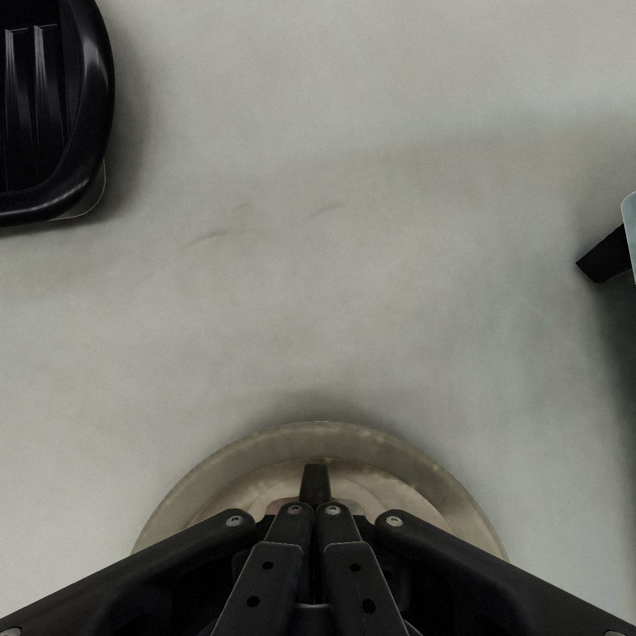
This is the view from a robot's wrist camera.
<question>gripper has to go left to reach point column 556, row 232?</question>
<answer>no</answer>
<question>Tell me the end-effector-frame translation to point column 159, row 448. No need to be exact.</question>
<answer>left 8 centimeters, up 1 centimeter, forward 2 centimeters</answer>
<question>How far away from the fingertips is point column 317, row 410? No need to be exact.</question>
<answer>approximately 3 centimeters</answer>
<question>Vertical misalignment, gripper frame, to point column 556, row 232: how much and which way? No need to be exact.</question>
<answer>up 13 centimeters</answer>
